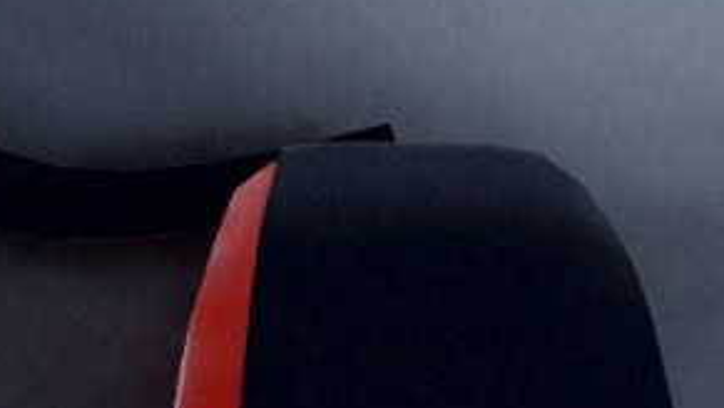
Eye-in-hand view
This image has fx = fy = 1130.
Prompt: Say whether the spot at pixel (349, 339) is located less than 4 centimeters from the camera that shot this. Answer in JSON.
Response: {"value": false}

Prompt: Let me know the depth of the spot at pixel (150, 299). (in centimeters) Answer in JSON.
Response: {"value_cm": 14.3}

Prompt: Straight-line distance, the spot at pixel (359, 28) to the spot at pixel (150, 299) (centimeters)? Answer in JSON.
Response: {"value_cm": 4.4}

Prompt: Say which is nearer to the lens: the spot at pixel (329, 272) or the spot at pixel (150, 364). Answer in JSON.
Response: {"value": "spot at pixel (329, 272)"}

Prompt: The spot at pixel (359, 28): more than 30 centimeters from the lens or not? Answer in JSON.
Response: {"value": false}

Prompt: In this picture, how far from the camera is the spot at pixel (245, 267) (centimeters)? Answer in JSON.
Response: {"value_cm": 8.7}

Prompt: How far back from the lens is the spot at pixel (312, 36) (centimeters)? Answer in JSON.
Response: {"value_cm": 13.3}

